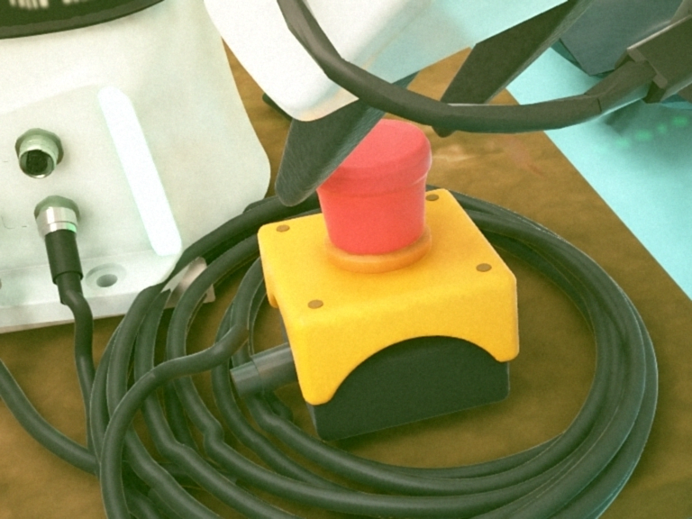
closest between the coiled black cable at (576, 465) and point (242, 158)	the coiled black cable at (576, 465)
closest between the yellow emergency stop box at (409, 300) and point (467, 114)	point (467, 114)
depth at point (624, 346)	0.406 m
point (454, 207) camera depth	0.417 m
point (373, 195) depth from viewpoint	0.365 m
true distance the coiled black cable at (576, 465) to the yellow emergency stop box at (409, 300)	0.073 m
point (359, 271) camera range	0.382 m
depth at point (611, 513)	0.379 m
